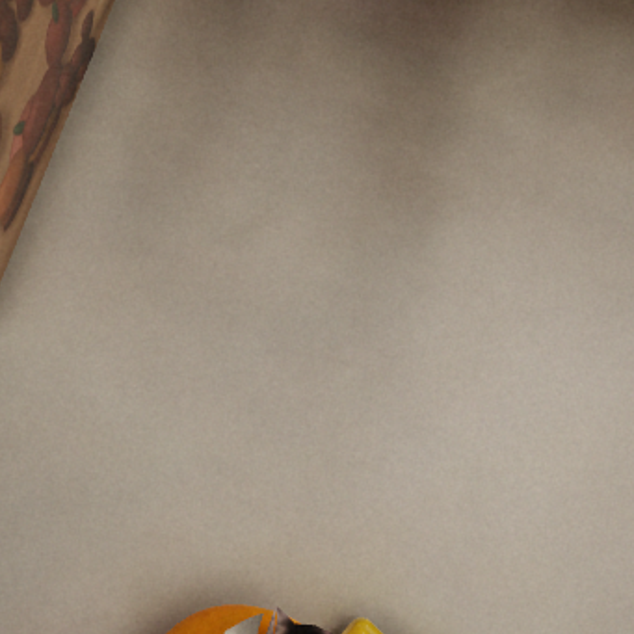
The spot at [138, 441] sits 21.8 cm from the camera.
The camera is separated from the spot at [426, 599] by 21.4 cm.
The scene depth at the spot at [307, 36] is 24.1 cm.
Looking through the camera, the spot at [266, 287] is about 22.7 cm away.
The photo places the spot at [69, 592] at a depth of 21.1 cm.
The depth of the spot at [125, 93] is 23.5 cm.
